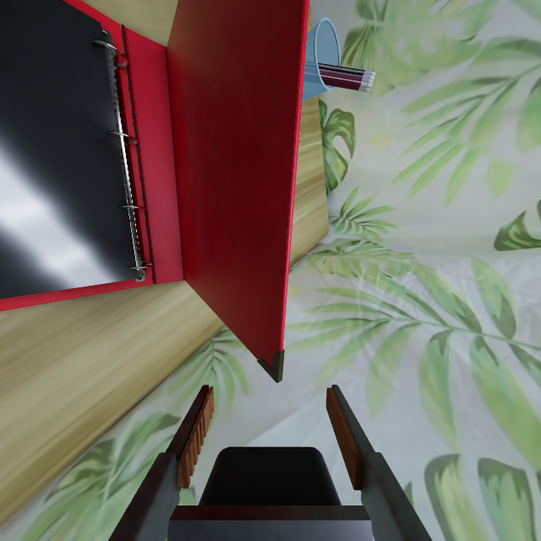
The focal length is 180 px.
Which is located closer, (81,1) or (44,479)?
(81,1)

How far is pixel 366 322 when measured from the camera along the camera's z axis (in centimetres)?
34.3

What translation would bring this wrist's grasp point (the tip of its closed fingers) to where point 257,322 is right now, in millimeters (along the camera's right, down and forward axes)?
(-10, -38, 28)

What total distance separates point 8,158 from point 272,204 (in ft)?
0.862

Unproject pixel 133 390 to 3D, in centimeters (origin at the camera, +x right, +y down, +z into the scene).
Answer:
(-23.7, 20.6, 31.2)

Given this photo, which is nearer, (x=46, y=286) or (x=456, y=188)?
(x=46, y=286)

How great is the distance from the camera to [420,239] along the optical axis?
0.498 metres

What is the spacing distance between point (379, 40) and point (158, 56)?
1.521 feet

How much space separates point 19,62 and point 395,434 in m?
0.545

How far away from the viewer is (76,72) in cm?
18.6

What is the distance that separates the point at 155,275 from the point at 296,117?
299mm

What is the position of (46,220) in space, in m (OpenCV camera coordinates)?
(-0.239, -0.054, 0.193)

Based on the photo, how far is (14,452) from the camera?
0.749 feet

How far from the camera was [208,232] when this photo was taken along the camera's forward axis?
0.649 ft

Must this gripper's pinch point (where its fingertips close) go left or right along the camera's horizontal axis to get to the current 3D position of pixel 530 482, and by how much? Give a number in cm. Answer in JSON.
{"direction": "right", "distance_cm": 25.9}

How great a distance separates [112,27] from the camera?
0.681ft

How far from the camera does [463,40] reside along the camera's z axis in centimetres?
32.7

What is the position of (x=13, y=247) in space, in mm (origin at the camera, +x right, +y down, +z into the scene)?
(-258, -23, 182)

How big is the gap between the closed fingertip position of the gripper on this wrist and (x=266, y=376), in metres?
0.215

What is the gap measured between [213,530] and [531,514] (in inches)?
13.42

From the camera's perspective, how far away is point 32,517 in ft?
0.782

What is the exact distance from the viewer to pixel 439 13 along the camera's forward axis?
12.97 inches

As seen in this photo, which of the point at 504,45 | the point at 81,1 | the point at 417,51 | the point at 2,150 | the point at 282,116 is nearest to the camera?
the point at 282,116

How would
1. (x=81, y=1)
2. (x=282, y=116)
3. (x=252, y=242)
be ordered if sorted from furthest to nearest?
(x=81, y=1), (x=252, y=242), (x=282, y=116)

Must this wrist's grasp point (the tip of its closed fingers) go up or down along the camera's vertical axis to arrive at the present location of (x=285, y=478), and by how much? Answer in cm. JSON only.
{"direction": "up", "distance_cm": 4.0}

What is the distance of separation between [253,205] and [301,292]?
1.199 ft

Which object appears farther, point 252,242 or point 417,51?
point 417,51
